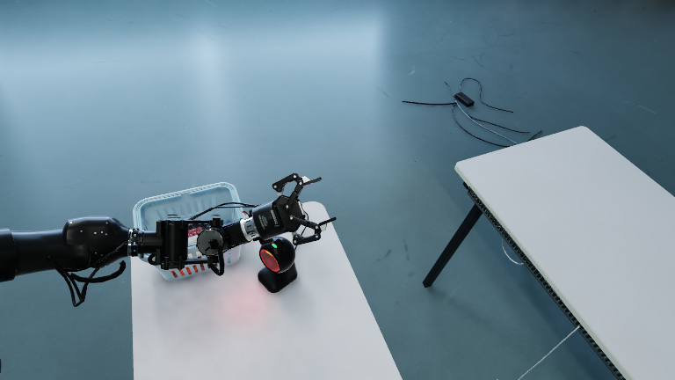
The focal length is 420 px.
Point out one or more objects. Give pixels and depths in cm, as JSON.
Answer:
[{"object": "black barcode scanner", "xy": [280, 266], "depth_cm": 108.8}, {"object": "table", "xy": [458, 238], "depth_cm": 175.1}]

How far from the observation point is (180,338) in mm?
1044

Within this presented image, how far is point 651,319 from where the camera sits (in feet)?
3.849

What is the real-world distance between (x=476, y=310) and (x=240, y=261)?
129.3cm

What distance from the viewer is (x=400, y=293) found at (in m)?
2.042

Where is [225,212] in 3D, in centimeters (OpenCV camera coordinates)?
(-34.2, 6.8, 126.9)

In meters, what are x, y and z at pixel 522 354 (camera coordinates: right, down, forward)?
(0.830, 0.739, 1.863)

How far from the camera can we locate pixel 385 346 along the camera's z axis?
106.8 centimetres

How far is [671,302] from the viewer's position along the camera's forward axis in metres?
1.220

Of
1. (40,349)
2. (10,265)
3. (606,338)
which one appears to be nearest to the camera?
(10,265)

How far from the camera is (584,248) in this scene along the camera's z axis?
1341 millimetres

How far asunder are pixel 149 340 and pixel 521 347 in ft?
5.230

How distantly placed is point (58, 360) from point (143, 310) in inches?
38.05

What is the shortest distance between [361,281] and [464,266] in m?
0.560

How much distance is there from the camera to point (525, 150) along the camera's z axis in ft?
5.524

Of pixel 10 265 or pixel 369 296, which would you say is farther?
pixel 369 296

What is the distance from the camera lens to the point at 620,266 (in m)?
1.298

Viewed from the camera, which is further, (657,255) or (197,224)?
(657,255)
